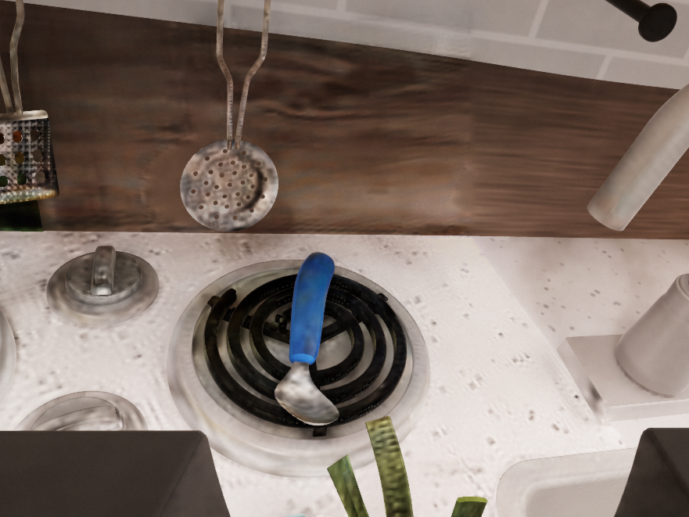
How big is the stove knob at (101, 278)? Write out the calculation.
True span ≈ 3.6 cm
Opposite edges: (72, 297), (133, 259)
Span in the image = √((133 − 72)² + (297 − 259)²) = 72 px
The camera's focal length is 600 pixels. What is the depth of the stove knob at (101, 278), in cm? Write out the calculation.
Distance from the camera = focal length × true span ÷ span in the image = 600 × 3.6 ÷ 72 = 30.0 cm
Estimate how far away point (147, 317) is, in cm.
31.5
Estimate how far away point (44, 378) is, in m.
0.275
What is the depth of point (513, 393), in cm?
32.9
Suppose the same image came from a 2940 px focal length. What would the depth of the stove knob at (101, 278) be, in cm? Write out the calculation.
Distance from the camera = focal length × true span ÷ span in the image = 2940 × 3.6 ÷ 72 = 147.0 cm
